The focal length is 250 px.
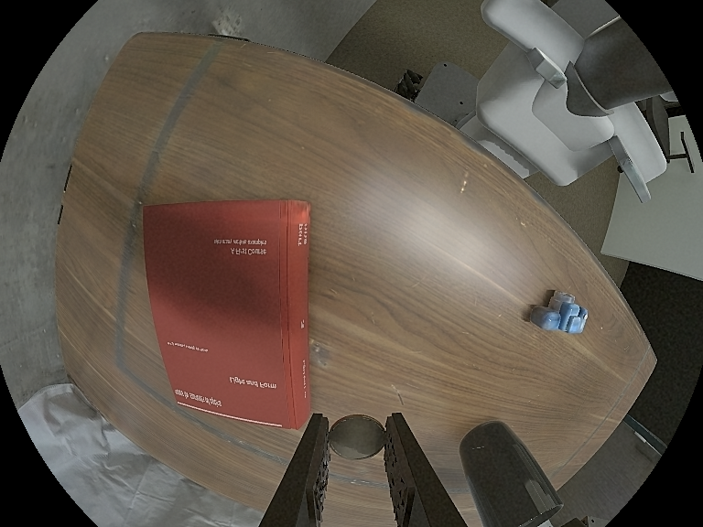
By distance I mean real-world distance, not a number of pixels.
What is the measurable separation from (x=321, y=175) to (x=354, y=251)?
76mm

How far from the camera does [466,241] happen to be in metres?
0.23

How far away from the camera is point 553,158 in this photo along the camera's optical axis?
40.4cm

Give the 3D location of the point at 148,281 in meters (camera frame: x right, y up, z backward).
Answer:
(-0.204, -0.018, -0.196)

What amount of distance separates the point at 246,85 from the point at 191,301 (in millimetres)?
222

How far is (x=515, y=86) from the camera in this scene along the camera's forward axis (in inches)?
12.62

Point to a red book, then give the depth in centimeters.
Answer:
(239,341), 20.8 centimeters

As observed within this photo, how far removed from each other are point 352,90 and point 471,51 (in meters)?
1.38

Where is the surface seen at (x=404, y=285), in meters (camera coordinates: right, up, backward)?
(0.051, -0.021, -0.239)

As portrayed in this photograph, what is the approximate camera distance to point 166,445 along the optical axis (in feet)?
0.96

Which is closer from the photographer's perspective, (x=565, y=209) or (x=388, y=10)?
(x=388, y=10)

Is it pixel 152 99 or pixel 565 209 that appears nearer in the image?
pixel 152 99

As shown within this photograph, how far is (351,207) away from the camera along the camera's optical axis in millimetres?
224

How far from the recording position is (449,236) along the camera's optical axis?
231mm

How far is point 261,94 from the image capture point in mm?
201

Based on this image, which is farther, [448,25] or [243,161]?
[448,25]

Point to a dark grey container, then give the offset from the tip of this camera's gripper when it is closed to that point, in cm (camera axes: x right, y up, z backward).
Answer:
[513, 494], offset (16.8, -16.8, -5.4)

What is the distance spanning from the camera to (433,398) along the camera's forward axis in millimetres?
266

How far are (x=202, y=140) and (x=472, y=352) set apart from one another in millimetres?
377

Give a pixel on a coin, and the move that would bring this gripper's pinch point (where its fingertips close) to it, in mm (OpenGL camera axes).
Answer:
(367, 443), offset (4, 0, 2)
